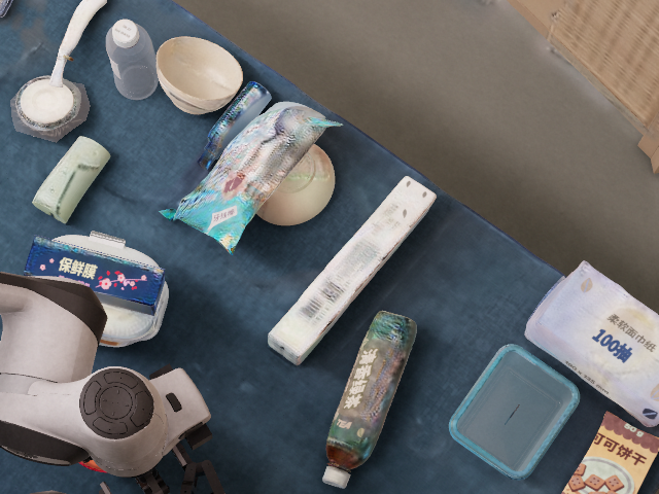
Measured from the camera, the dark blue box at 128,293 is 6 ft away.
From the viewpoint of this photo, the spot at 589,310 is 7 ft away.
The depth of the white long box at 304,320 is 7 ft.
As far as I can tell, the beige bowl at 183,72 is 7 ft from the camera.
The lavender tissue pack at 604,326 lies at roughly 7 ft from the camera.
